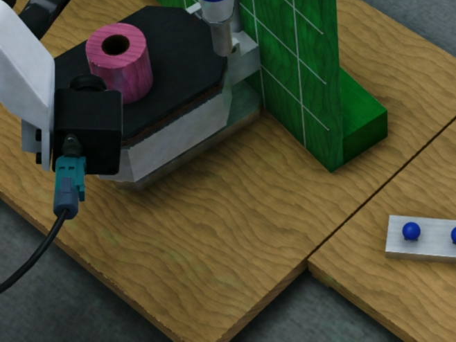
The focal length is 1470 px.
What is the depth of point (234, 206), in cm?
82.4
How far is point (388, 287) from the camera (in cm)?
78.2
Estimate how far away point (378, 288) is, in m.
0.783
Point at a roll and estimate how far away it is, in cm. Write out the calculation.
Pixel: (107, 46)
Opposite edges: (110, 24), (129, 103)
Span in the image = √((129 − 110)² + (103 − 24)²) = 81 px
Physical span ≈ 4.3 cm
Distance = focal length × physical span / span in the image = 1470 × 4.3 / 81 = 78.0 cm
